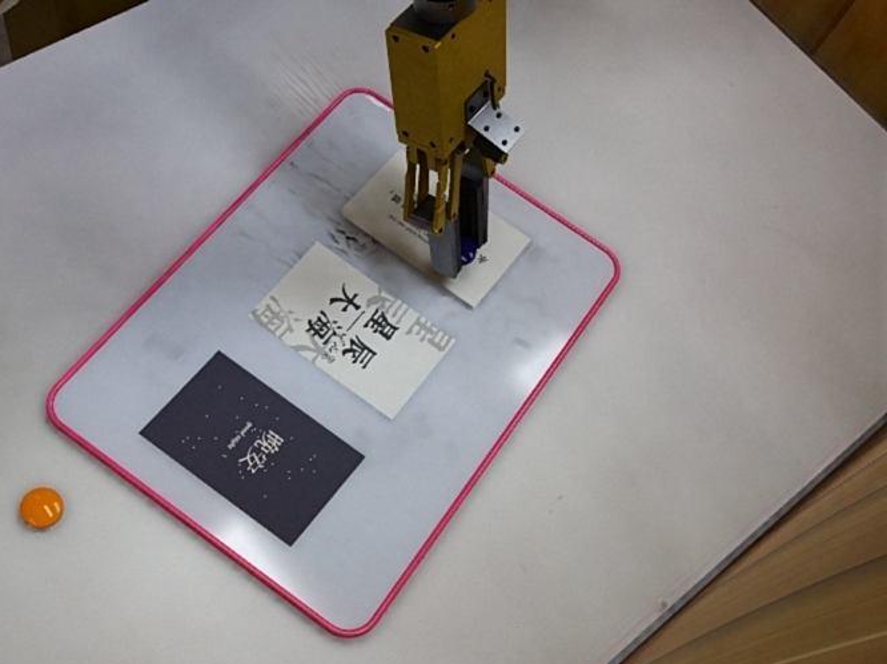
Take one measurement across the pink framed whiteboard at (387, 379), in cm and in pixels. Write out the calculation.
Actual size ≈ 30.0 cm
Edges: (198, 238), (492, 458)
Apparent size = √((492 - 198)² + (458 - 238)²) = 367 px
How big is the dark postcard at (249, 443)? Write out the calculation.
Actual size ≈ 14.2 cm
Edges: (179, 391), (327, 501)
Apparent size = √((327 - 179)² + (501 - 391)²) = 184 px
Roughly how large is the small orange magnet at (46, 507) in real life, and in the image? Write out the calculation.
Actual size ≈ 3.0 cm
Edges: (20, 507), (63, 507)
Apparent size = 63 - 20 = 43 px
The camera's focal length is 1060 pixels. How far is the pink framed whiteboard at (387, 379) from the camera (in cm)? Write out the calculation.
Depth = focal length · actual size / apparent size = 1060 · 30.0 / 367 = 86.6 cm
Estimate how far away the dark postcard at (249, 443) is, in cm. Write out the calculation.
Depth = focal length · actual size / apparent size = 1060 · 14.2 / 184 = 81.8 cm
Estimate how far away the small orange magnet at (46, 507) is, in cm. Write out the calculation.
Depth = focal length · actual size / apparent size = 1060 · 3.0 / 43 = 74.0 cm
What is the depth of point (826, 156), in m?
1.03
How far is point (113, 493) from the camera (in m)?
0.78
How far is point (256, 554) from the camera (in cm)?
77.1
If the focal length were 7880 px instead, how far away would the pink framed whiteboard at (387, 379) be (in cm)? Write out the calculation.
Depth = focal length · actual size / apparent size = 7880 · 30.0 / 367 = 644.1 cm
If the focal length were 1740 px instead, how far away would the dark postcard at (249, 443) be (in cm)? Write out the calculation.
Depth = focal length · actual size / apparent size = 1740 · 14.2 / 184 = 134.3 cm
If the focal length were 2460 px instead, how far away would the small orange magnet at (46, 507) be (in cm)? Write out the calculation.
Depth = focal length · actual size / apparent size = 2460 · 3.0 / 43 = 171.6 cm
